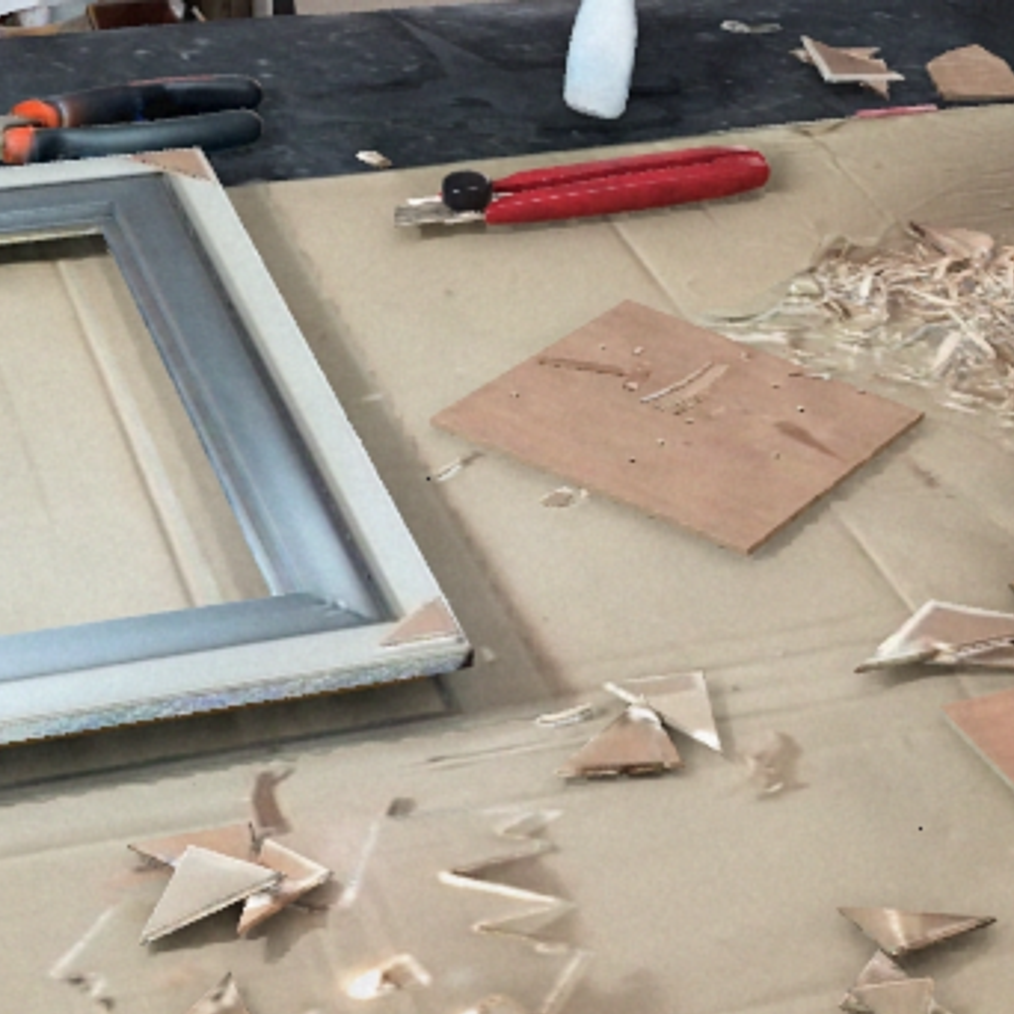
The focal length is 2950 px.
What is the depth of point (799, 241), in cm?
122.7
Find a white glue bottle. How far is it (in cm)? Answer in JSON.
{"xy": [603, 78], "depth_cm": 131.4}
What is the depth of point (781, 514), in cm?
104.6
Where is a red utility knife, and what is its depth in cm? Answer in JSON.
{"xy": [523, 191], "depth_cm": 123.4}
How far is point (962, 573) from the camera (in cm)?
102.8
